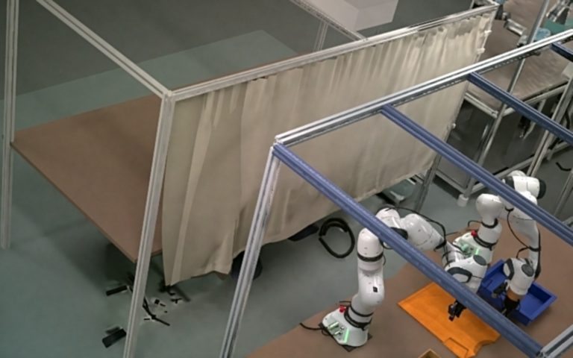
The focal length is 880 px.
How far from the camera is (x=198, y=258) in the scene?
4390 millimetres

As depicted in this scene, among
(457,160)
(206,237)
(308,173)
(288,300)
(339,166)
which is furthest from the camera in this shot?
(288,300)

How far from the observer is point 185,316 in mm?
5014

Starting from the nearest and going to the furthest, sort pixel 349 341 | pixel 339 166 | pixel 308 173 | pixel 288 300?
pixel 308 173, pixel 349 341, pixel 339 166, pixel 288 300

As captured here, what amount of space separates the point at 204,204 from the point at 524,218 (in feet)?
4.989

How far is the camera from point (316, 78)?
424.6cm

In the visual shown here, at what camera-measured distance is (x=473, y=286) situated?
3891 millimetres

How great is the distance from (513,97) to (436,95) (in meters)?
1.510

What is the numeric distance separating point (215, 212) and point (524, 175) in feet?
5.036

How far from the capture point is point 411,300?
4.414 meters

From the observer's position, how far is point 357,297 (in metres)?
3.908

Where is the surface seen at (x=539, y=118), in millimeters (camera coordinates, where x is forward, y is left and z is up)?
(3627, -1037, 250)

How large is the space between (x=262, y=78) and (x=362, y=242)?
0.859m

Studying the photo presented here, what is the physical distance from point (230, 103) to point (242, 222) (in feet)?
2.705

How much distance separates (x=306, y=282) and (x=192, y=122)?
194.0cm

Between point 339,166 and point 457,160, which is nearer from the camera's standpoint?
point 457,160

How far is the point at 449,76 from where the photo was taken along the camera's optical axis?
12.346 ft

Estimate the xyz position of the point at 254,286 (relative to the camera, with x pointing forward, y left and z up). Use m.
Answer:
(5.329, 0.191, -0.650)

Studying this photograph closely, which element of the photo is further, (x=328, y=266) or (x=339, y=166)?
(x=328, y=266)

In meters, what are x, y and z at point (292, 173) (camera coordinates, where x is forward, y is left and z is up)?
(4.599, -0.029, 0.029)

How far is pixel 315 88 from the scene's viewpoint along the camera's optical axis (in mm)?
4291

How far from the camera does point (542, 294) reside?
15.116 feet

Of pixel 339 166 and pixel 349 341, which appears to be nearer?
pixel 349 341
